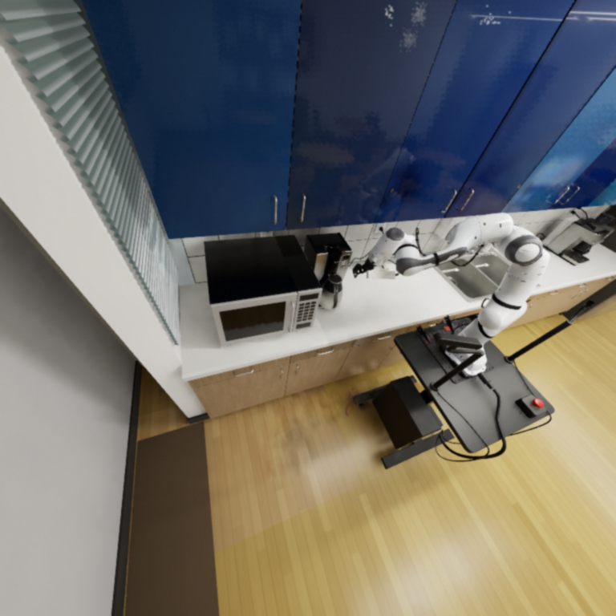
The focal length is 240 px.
Prompt: Check the photo: how much farther is the steel coffee carafe near (331,297) than the microwave near (265,277)? [mm] Answer in a sentence.
Response: From the viewpoint, the steel coffee carafe near (331,297) is farther than the microwave near (265,277) by approximately 283 millimeters.

Prompt: Camera distance of the point at (10,399)? [mm] Answer in a sentence.
Response: In camera coordinates, the point at (10,399) has a depth of 823 millimeters.

Prompt: The wooden cabinet door near (327,364) — depth? [mm] Answer in a sentence.
Response: The camera is separated from the wooden cabinet door near (327,364) by 1660 millimeters.

Prompt: Which lies at the greater depth: the point at (350,360) or the cupboard door near (376,59)? Answer in a sentence.
Response: Given the point at (350,360) and the cupboard door near (376,59), the farther one from the lens is the point at (350,360).

Prompt: Checking: how far is the point at (447,551) from my camera right now? [mm] Answer in a sentence.
Response: In camera coordinates, the point at (447,551) has a depth of 1476 millimeters.

